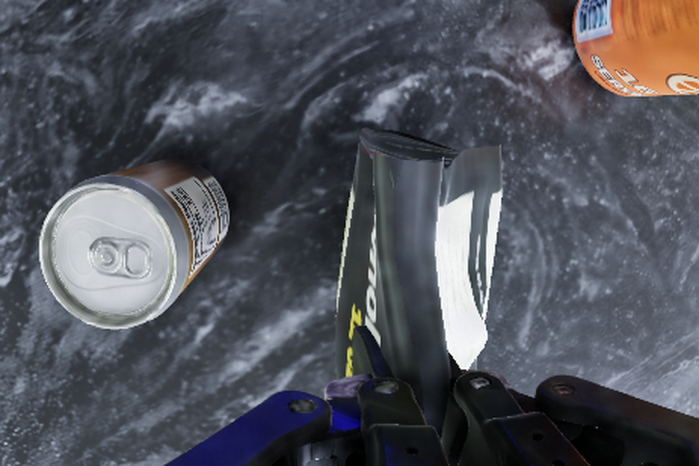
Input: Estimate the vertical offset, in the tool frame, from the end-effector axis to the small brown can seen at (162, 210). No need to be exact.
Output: In the gripper's frame, the vertical correction needed to align with the small brown can seen at (162, 210) is 0.04m up.
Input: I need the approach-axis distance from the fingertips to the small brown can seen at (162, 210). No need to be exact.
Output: The small brown can seen at (162, 210) is 0.04m ahead.
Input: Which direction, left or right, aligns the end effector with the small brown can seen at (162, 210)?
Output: Left for the small brown can seen at (162, 210).
